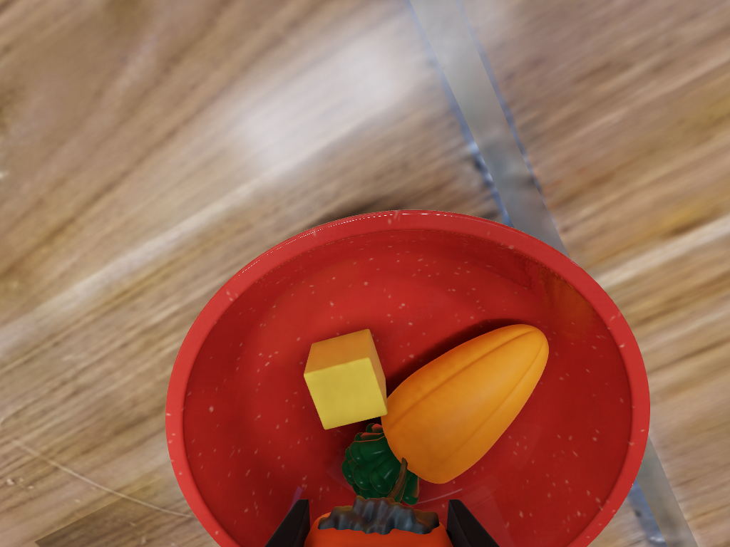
(1) What is the true 3D distance from the orange toy vegetable located at <449, 436> to the surface at <218, 58>?
Solution: Roughly 16.3 centimetres.
(2) Compute the depth of the orange toy vegetable located at <449, 436> in camera coordinates.
Solution: Its depth is about 16.0 centimetres.
(3) which one is more distant the yellow block located at <337, 384> or the surface at <717, 475>
Solution: Probably the surface at <717, 475>.
(4) The surface at <354, 115> or the surface at <497, 449>: which one is nearer the camera?
Solution: Closer: the surface at <354, 115>
